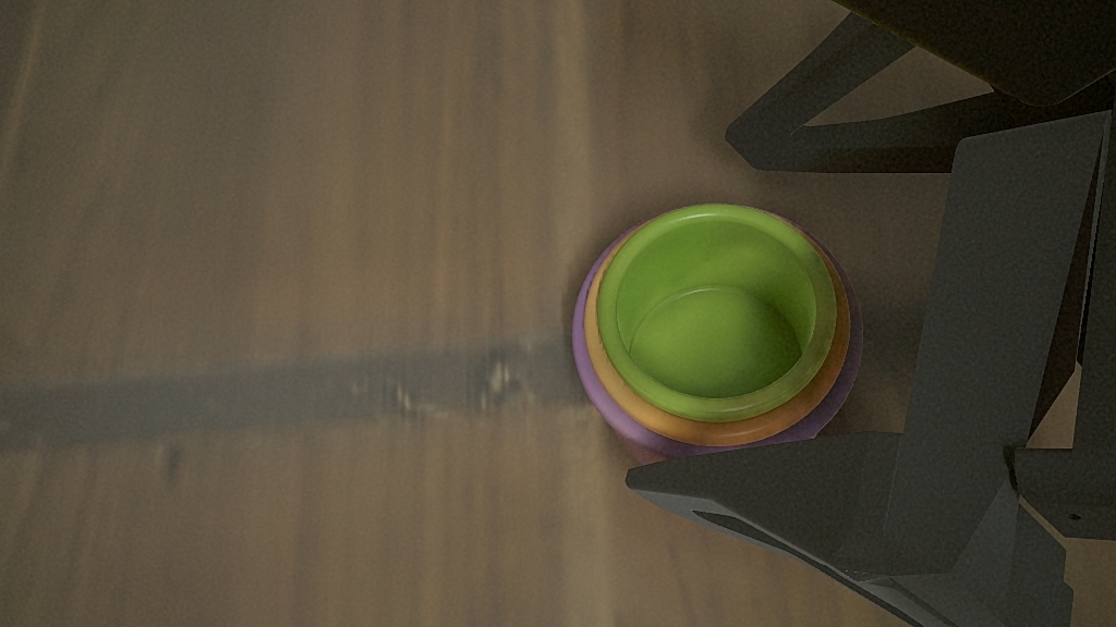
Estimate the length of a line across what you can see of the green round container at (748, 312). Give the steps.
Actual span: about 5.0 cm
Edges: (597, 312), (836, 312)
Apparent span = 836 - 597 = 239 px
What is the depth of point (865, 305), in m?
0.273
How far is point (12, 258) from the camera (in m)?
0.312
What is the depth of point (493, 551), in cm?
25.8
